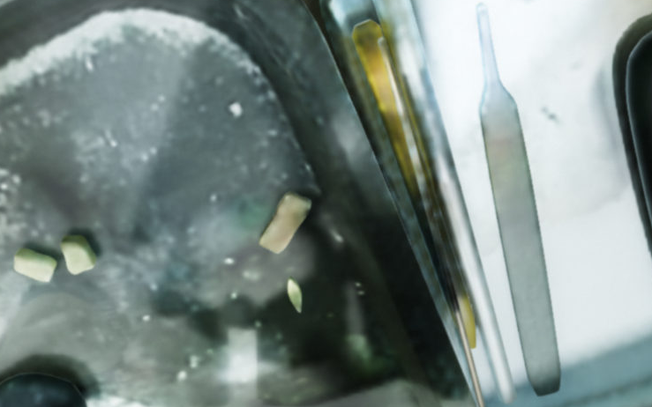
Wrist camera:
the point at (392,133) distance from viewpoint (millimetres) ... 200
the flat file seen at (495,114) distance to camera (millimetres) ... 204
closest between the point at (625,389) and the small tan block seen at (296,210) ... small tan block seen at (296,210)
